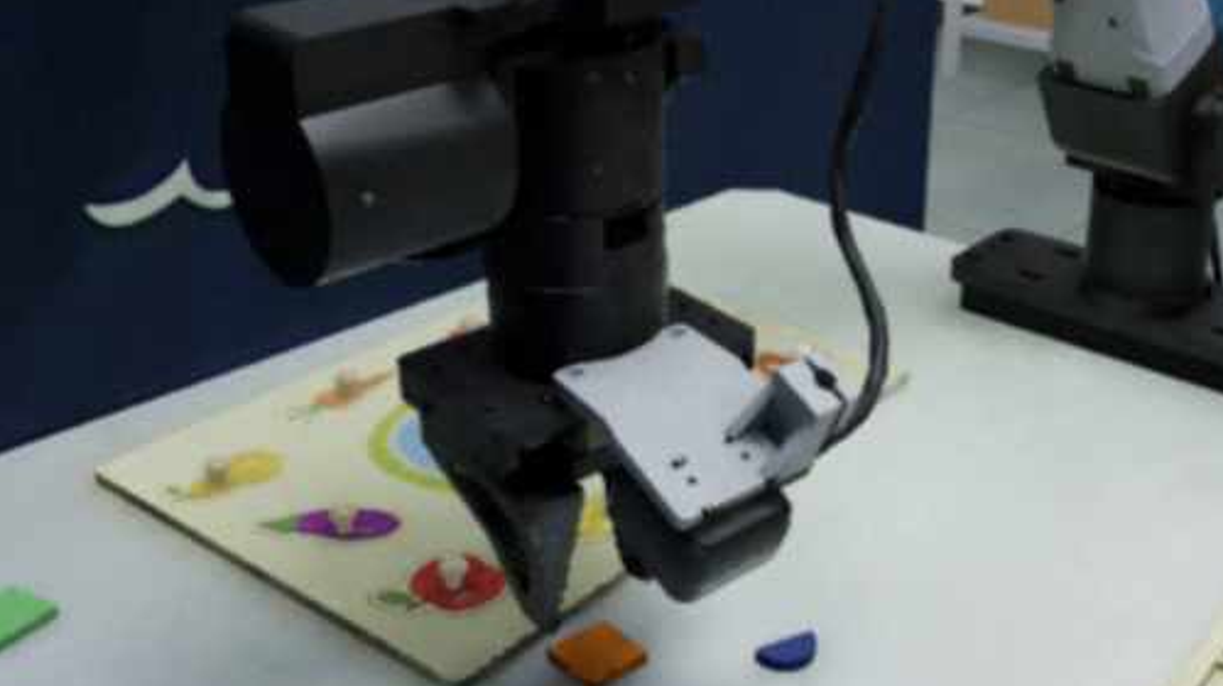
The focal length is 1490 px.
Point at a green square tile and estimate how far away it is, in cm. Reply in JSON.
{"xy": [6, 611], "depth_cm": 53.9}
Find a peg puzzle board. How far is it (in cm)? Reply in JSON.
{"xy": [324, 474], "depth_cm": 63.1}
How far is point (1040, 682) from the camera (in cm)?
52.2
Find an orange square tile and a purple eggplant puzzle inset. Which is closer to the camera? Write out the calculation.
Orange square tile: pixel (594, 650), depth ≈ 52.6 cm
Purple eggplant puzzle inset: pixel (312, 525), depth ≈ 59.4 cm
Depths: 52.6 < 59.4
Closer: orange square tile
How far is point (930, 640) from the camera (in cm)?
54.3
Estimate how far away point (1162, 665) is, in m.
0.532
